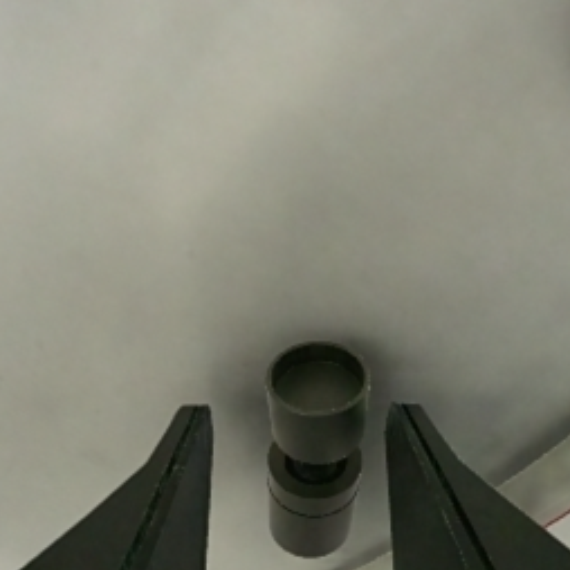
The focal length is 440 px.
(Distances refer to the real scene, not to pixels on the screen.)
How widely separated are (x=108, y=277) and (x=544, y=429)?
0.144m

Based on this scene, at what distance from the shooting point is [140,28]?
70 mm

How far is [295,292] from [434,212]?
36 mm

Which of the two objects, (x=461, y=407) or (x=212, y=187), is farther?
(x=461, y=407)

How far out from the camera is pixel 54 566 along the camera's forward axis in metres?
0.051

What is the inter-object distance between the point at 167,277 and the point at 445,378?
78mm

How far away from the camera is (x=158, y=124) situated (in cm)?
8.1

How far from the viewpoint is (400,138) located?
8.1 centimetres

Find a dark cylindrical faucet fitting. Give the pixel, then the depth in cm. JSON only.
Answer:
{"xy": [313, 479], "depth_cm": 10.9}

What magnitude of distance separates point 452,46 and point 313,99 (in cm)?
2.9

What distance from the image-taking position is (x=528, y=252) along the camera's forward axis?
9.2 centimetres

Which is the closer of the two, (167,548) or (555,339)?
(167,548)

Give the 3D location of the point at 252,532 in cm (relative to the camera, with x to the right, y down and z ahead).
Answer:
(-1.5, 10.7, 16.9)

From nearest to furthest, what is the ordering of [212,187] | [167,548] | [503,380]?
[167,548] → [212,187] → [503,380]

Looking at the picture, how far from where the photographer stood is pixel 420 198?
0.087 metres

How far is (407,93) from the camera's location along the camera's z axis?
7.6 cm

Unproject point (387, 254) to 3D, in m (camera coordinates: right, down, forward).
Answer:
(0.022, -0.007, 0.095)

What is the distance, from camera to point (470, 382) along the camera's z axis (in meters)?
0.115
